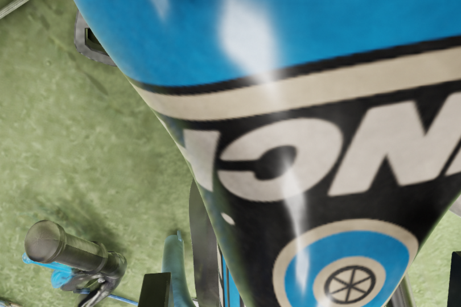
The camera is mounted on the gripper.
1. What advance is still needed to bring the fingertips level with the black handlebar seen at x=94, y=258, in cm? Number only.
36.1
2. Determine the left-right offset of the black handlebar seen at x=94, y=258 from the fingertips. (Unit: cm) Number only. Count left as positive.
+14.3
3. how to center the jaws on point x=115, y=84? left or right, up or down, how much
(Unit: cm) Number only. Count left and down as positive.
+11.2, -2.9
4. how far r the fingers from point x=64, y=102
(Unit: cm) Number only.
41.5
5. What's the along-axis gap between the gripper tips and point x=115, y=84, in cm? Number only.
37.8
